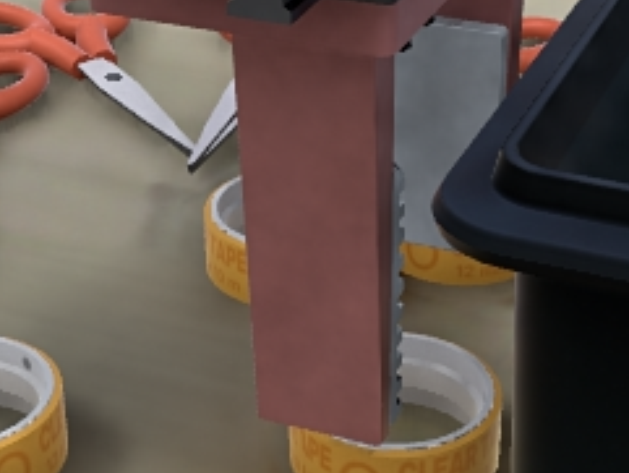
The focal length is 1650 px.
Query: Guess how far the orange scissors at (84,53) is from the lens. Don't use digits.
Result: Three hundred ninety-six millimetres
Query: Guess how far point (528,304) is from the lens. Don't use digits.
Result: One hundred ninety-three millimetres
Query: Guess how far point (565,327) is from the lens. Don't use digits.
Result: One hundred ninety millimetres
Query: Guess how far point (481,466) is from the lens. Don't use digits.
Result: Two hundred sixty millimetres
